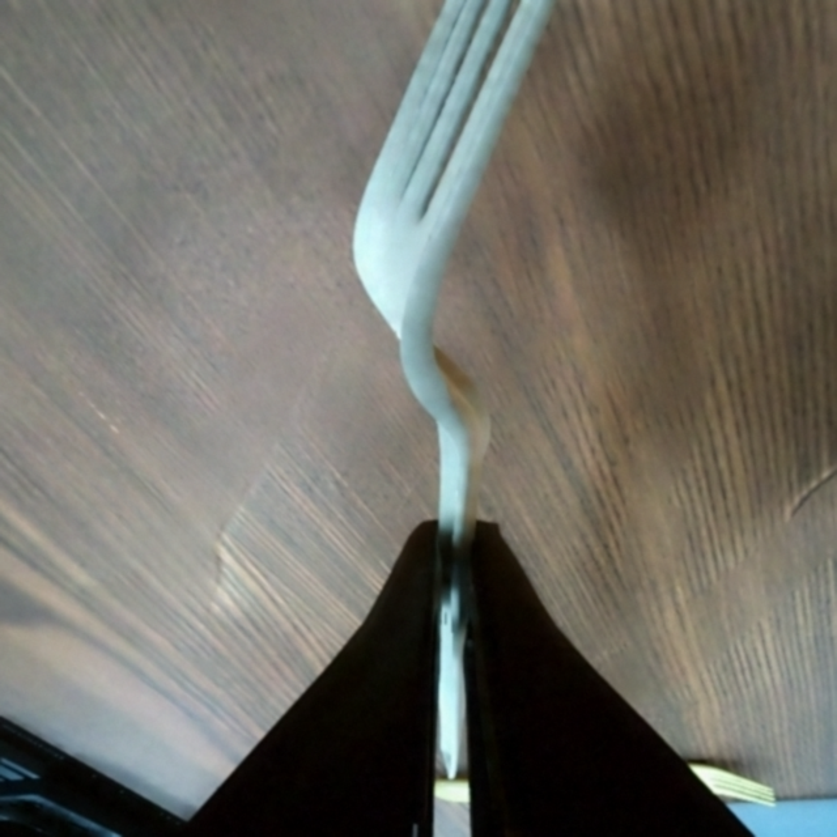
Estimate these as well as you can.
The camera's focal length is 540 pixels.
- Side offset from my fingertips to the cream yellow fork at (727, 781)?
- The TCP must translate sideways to align with the cream yellow fork at (727, 781), by 5.0 inches to the right.
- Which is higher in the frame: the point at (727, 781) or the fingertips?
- In the frame, the fingertips appear higher than the point at (727, 781).
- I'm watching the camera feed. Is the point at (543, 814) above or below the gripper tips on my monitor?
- The point at (543, 814) appears below the gripper tips in the picture.
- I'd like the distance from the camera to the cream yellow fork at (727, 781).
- The estimated depth of the cream yellow fork at (727, 781) from the camera is 9.3 inches.
